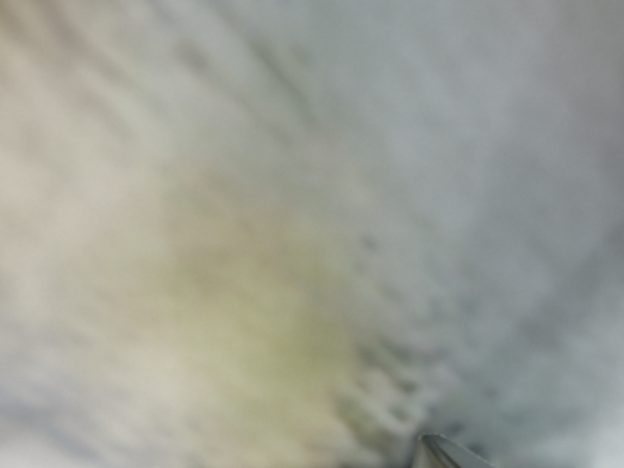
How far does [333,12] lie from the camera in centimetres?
7.1

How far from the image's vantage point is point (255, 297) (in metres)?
0.085

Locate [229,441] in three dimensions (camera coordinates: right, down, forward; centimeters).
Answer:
(-1.3, 3.1, 9.6)

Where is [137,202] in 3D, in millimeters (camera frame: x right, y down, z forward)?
(-21, -4, 74)

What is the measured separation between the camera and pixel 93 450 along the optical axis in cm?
9.1

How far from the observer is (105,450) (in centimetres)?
9.1

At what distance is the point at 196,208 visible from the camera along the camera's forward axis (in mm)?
77

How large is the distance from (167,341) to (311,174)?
0.097 ft

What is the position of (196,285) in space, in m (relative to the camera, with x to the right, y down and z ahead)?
(-0.015, 0.007, 0.082)

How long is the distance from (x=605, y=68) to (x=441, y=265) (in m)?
0.028

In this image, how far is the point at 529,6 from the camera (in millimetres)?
76

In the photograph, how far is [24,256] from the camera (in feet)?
0.242

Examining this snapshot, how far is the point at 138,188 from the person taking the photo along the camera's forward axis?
0.242 ft

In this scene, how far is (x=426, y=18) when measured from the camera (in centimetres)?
7.4
